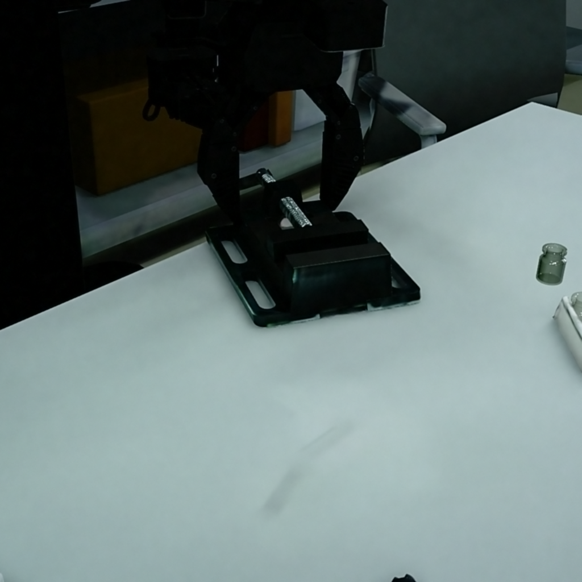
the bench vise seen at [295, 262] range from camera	667 mm
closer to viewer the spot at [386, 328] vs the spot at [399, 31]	the spot at [386, 328]
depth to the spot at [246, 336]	664 mm
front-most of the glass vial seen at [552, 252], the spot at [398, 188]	the glass vial seen at [552, 252]
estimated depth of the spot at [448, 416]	588 mm
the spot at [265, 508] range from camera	512 mm
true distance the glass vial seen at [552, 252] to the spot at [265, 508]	347 mm
